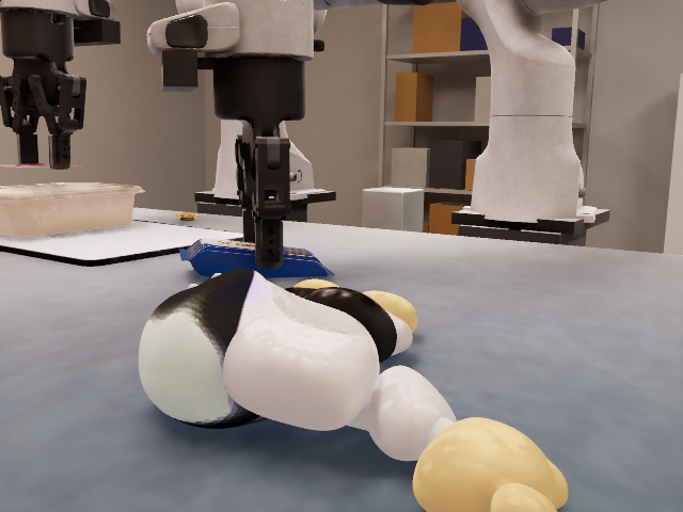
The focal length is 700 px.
**Question:** depth of the spot at <266, 60>
I need it in metres.
**Answer:** Around 0.537 m

**Question:** The white board at <83, 245> and the beige food box lid at <67, 187>: how much farther off is the second one? I need it in metres.
**Answer:** Around 0.149 m

**Question:** What's the depth of the spot at <1, 195> in this frame? I need it in metres.
**Answer:** Around 0.712 m

**Question:** Tell me the distance between the camera and the spot at <511, 79>. I need it in metres.
**Answer:** Around 0.924 m

